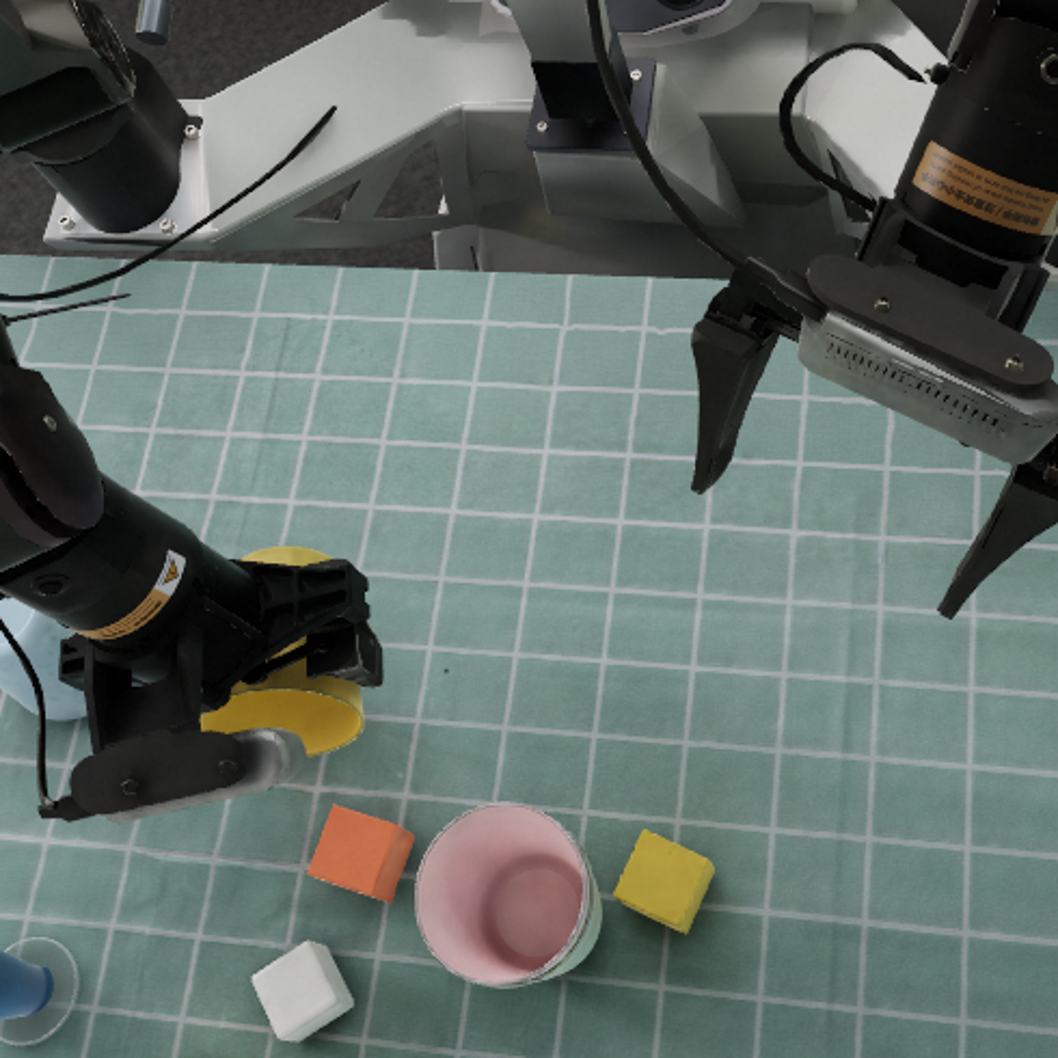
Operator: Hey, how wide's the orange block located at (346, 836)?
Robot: 4.6 centimetres
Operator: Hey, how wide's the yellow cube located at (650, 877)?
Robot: 4.1 centimetres
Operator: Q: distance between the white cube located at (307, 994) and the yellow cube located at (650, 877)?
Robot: 17.3 centimetres
